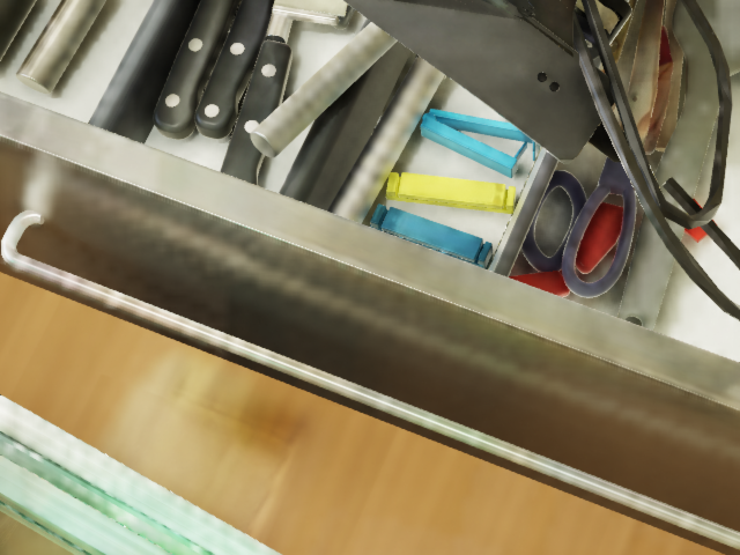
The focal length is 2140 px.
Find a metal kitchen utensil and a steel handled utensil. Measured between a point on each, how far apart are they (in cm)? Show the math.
Metal kitchen utensil: pixel (414, 98), depth ≈ 107.9 cm
Steel handled utensil: pixel (47, 44), depth ≈ 111.4 cm
Gap in the image plane ≈ 19.3 cm
Depth gap = 111.4 - 107.9 = 3.5 cm
Straight-line distance = √(gap in the image plane² + depth gap²) = √(19.3² + 3.5²) = 19.6 cm
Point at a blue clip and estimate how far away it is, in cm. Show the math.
Pixel: (439, 133)
Edge pixels: (429, 112), (521, 156)
Size in pixels = √((521 - 429)² + (156 - 112)²) = 102 px
Actual size ≈ 5.3 cm
Depth = focal length × actual size / size in pixels = 2140 × 5.3 / 102 = 111.2 cm
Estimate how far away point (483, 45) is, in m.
0.86
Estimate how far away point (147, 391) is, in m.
1.82
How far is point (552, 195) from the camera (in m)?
1.08
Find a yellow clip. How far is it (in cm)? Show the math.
Pixel: (443, 190)
Edge pixels: (387, 185), (515, 199)
Size in pixels = √((515 - 387)² + (199 - 185)²) = 129 px
Actual size ≈ 6.5 cm
Depth = focal length × actual size / size in pixels = 2140 × 6.5 / 129 = 107.8 cm
